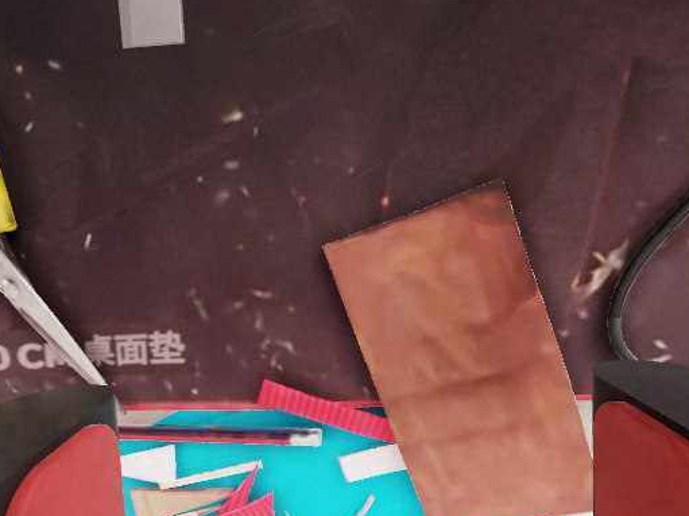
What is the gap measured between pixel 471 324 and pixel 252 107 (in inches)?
4.88

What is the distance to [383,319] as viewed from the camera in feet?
0.50

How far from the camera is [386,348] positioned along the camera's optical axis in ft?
0.50

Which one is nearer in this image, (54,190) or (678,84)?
(678,84)

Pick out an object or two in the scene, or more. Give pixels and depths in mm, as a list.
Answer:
- glue gun cord (619, 290): 135 mm
- red corrugated paper strip (370, 425): 164 mm
- scissors (12, 280): 182 mm
- red black pencil (174, 433): 182 mm
- white paper wedge (162, 473): 191 mm

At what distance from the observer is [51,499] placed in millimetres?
57

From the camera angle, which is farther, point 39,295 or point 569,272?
point 39,295

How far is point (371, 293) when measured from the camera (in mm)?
152

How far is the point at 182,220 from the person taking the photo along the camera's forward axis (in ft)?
0.56

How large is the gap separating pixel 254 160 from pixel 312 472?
0.492ft

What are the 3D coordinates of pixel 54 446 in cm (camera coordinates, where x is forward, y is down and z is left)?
(6.2, 3.3, 5.0)

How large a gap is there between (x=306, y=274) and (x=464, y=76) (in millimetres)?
97

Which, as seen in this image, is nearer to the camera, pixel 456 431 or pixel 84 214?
pixel 456 431

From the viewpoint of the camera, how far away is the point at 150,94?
16.3cm

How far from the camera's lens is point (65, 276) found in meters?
0.19

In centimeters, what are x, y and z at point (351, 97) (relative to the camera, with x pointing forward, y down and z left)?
(14.7, -6.2, -0.3)

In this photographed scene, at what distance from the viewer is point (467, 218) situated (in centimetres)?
14.1

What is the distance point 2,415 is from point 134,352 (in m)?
0.12
